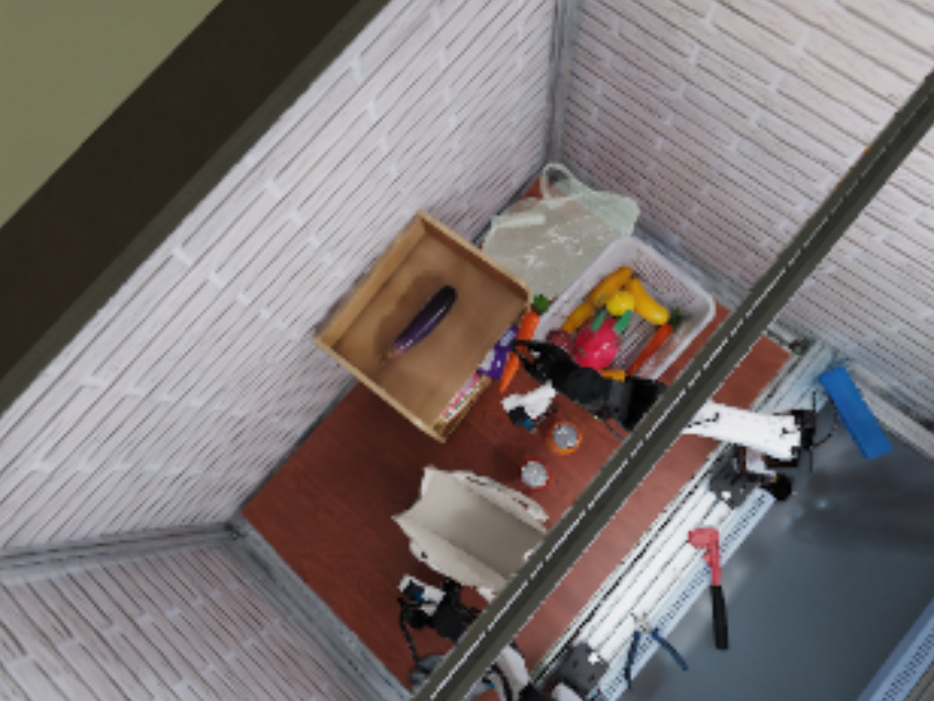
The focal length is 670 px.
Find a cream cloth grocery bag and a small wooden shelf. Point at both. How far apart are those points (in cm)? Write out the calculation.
Cream cloth grocery bag: at (474, 523), depth: about 148.3 cm
Small wooden shelf: at (468, 344), depth: about 126.3 cm
Difference in the image plane: about 41.1 cm
Depth difference = 148.3 - 126.3 = 22.0 cm
Distance = sqrt(difference in the image plane^2 + depth difference^2) = sqrt(41.1^2 + 22.0^2) = 46.6 cm
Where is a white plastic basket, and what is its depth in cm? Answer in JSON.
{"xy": [689, 317], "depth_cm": 149.1}
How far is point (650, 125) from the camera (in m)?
1.26
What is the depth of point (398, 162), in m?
1.06
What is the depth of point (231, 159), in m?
0.75
